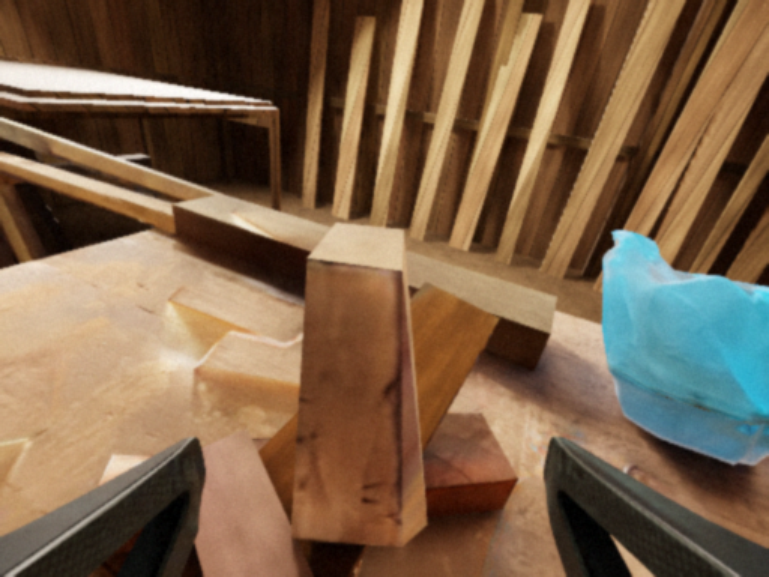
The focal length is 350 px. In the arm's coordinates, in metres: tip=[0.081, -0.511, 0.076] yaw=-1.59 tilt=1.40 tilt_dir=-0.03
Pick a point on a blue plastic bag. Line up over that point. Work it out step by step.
Blue plastic bag: at (715, 338)
Where the gripper would land: below the image
Gap right in the image ≈ 0.337 m
Gap up in the image ≈ 0.208 m
Image right, in the arm's axes = (cos(yaw), sin(yaw)) = (cos(-1.59), sin(-1.59)) = (-0.019, -1.000)
Image up, in the arm's axes = (-sin(yaw), cos(yaw)) = (1.000, -0.019)
Move = gap right × image right + gap up × image up = 0.337 × (-0.019, -1.000) + 0.208 × (1.000, -0.019) = (0.202, -0.341) m
New position = tip + move = (0.081, -0.511) + (0.202, -0.341) = (0.283, -0.852) m
Distance to move = √(0.202² + (-0.341)²) = 0.396 m
Lined up already (within 0.02 m)? 0.396 ≥ 0.02, so no
